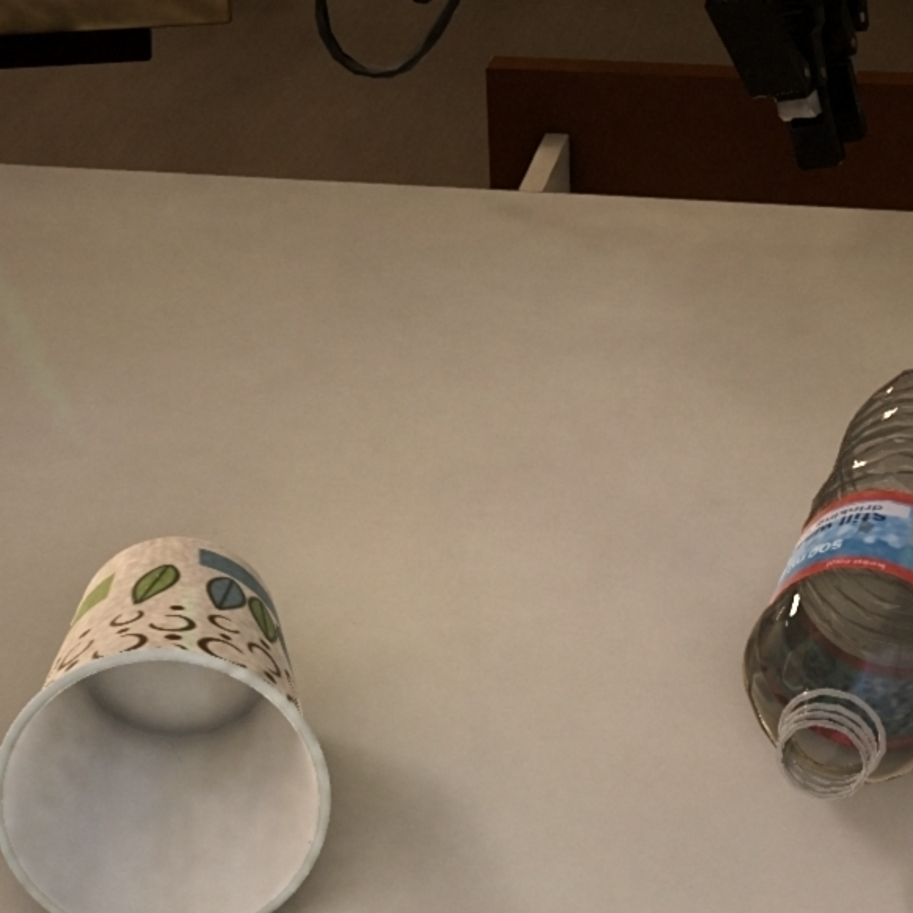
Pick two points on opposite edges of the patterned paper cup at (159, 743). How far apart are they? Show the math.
Real size ≈ 8.4 cm
Opposite edges: (45, 680), (324, 834)
Apparent size = √((324 - 45)² + (834 - 680)²) = 319 px
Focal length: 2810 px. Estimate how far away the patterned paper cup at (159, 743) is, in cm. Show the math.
Depth = focal length · real size / apparent size = 2810 · 8.4 / 319 = 74.0 cm
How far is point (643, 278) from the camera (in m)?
1.13
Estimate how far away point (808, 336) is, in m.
1.08
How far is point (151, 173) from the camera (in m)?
1.22
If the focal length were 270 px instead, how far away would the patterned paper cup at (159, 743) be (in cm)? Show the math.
Depth = focal length · real size / apparent size = 270 · 8.4 / 319 = 7.1 cm
